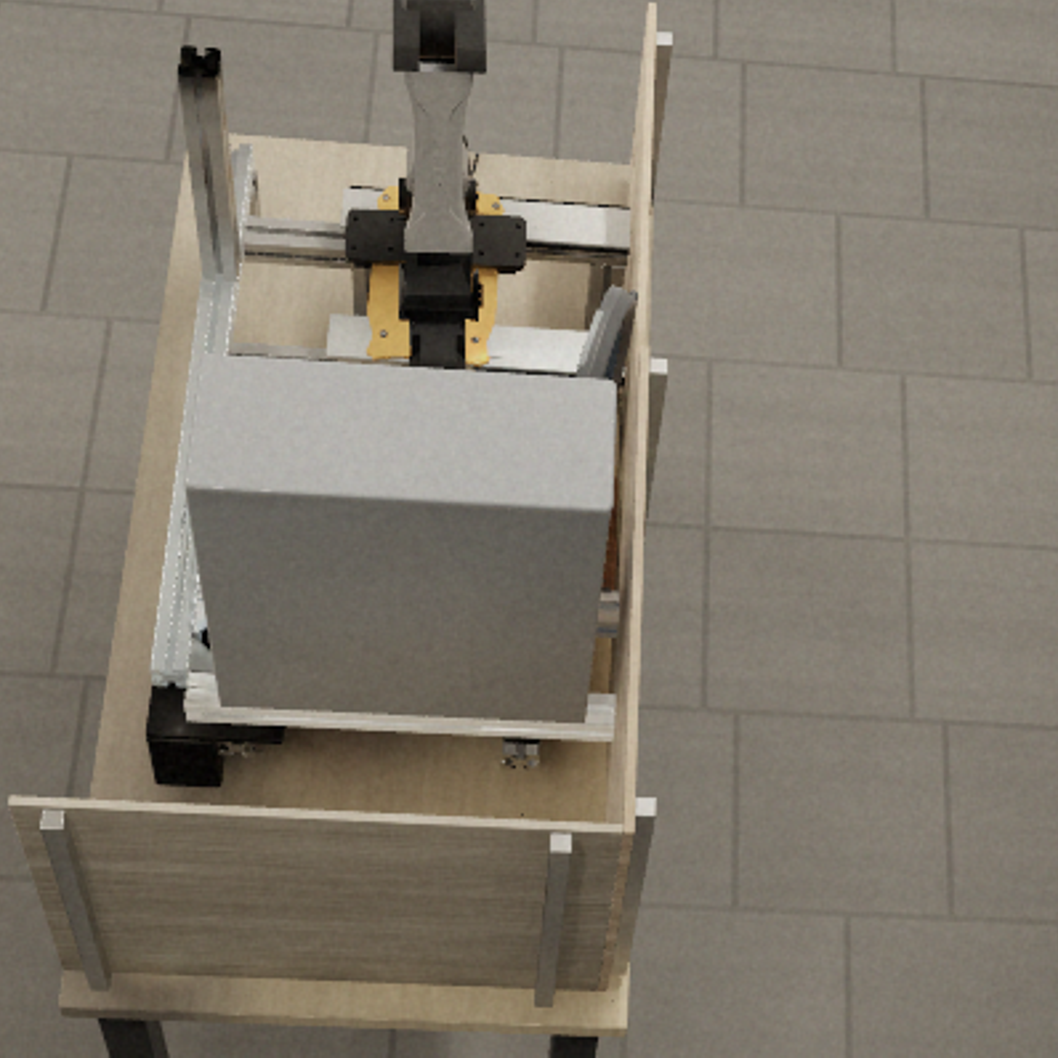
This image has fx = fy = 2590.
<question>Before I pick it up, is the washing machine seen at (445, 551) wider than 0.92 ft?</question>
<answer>yes</answer>
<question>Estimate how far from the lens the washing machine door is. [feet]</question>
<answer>8.5 ft</answer>
